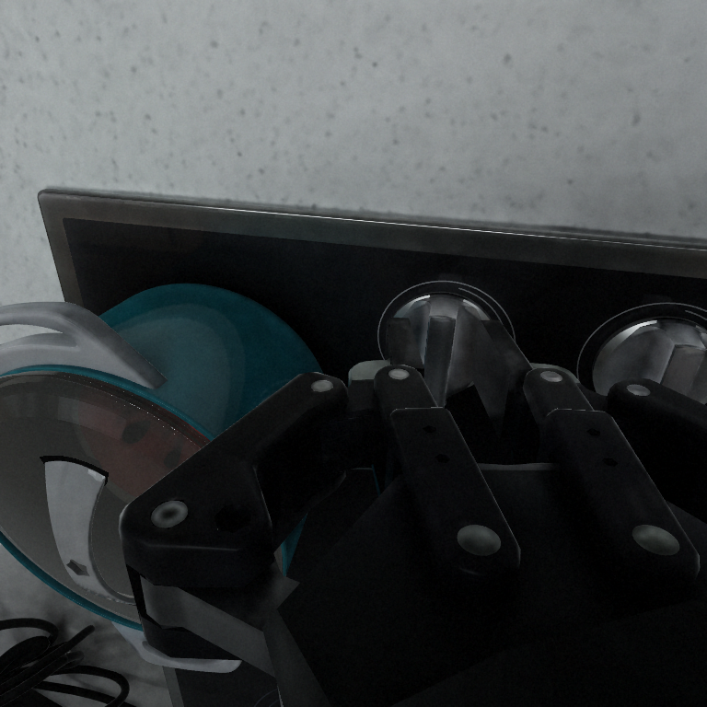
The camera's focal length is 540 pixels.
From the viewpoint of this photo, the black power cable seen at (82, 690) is 416 mm away.
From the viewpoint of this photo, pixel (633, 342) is 182 mm away.
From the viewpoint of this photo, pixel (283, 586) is 83 mm away.
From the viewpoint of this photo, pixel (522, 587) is 75 mm away.
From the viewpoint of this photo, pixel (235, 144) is 191 mm away.
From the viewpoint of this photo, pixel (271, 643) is 72 mm away.
